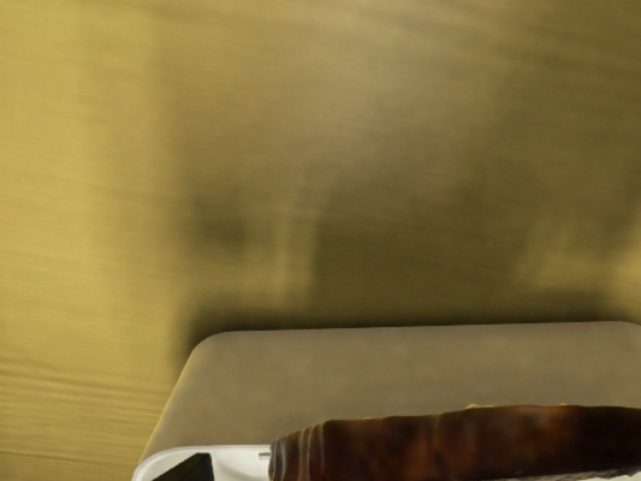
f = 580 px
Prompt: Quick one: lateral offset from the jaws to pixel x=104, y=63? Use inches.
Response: left by 3.0 in

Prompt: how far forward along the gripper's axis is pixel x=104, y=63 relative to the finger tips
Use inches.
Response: approx. 2.0 in

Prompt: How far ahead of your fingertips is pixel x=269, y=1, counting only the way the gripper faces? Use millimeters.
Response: approx. 49 mm

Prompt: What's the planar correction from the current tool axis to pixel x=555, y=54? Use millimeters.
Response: right by 31 mm / up by 82 mm

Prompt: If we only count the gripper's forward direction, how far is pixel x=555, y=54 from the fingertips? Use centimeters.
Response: approx. 5.2 cm

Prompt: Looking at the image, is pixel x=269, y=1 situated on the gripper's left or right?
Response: left

